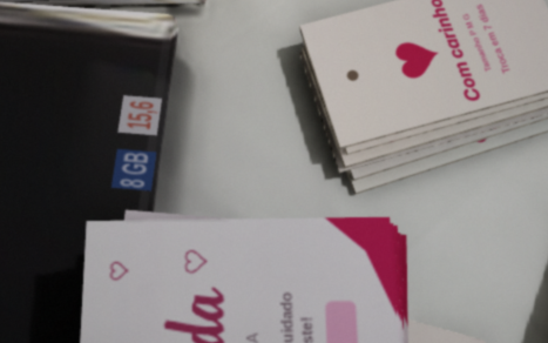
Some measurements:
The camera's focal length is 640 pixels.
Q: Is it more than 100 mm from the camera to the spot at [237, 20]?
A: Yes
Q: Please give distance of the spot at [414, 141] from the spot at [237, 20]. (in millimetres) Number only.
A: 85
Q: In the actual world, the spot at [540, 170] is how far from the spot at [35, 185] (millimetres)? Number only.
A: 181
